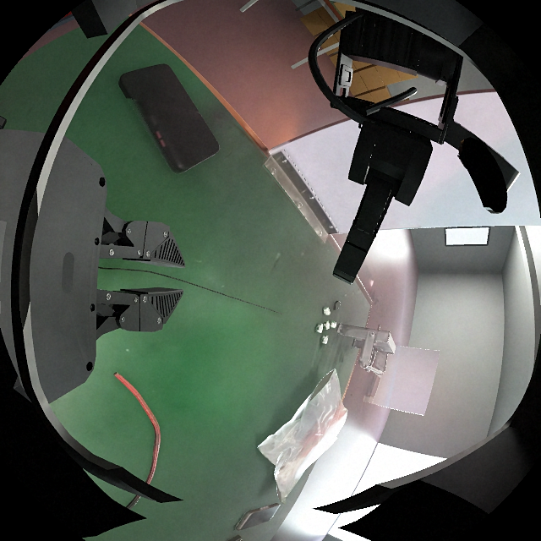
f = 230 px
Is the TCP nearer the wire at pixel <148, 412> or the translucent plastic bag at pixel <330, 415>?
The wire.
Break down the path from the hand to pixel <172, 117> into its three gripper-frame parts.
Left: 2.7 cm, then up: 19.7 cm, then forward: 0.8 cm.
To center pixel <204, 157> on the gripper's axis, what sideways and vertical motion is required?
Right: 1.0 cm, then up: 15.3 cm.
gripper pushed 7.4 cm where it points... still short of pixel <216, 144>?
No.
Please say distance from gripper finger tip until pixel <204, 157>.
Approx. 16.0 cm.
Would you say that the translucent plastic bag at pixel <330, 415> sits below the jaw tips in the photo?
Yes.
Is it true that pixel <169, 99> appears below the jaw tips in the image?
No.
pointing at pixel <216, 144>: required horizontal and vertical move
Right: 2.2 cm, then up: 18.0 cm.
